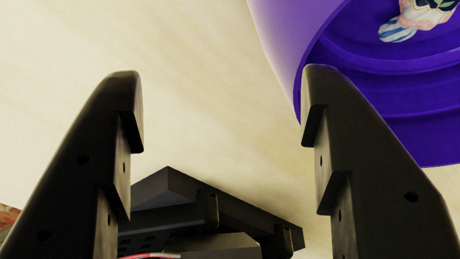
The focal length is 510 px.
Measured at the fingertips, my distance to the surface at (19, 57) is 4in.
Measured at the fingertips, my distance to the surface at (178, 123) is 4in.
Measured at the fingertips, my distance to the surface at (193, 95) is 4in.
